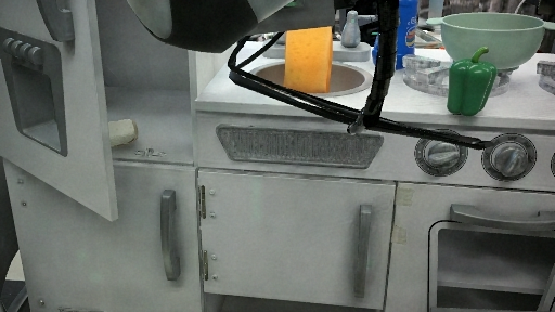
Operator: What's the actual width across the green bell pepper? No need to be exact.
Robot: 5 centimetres
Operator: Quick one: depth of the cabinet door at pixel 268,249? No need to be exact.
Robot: 78 centimetres
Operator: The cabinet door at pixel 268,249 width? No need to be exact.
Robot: 24 centimetres
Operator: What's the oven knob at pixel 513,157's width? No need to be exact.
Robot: 3 centimetres
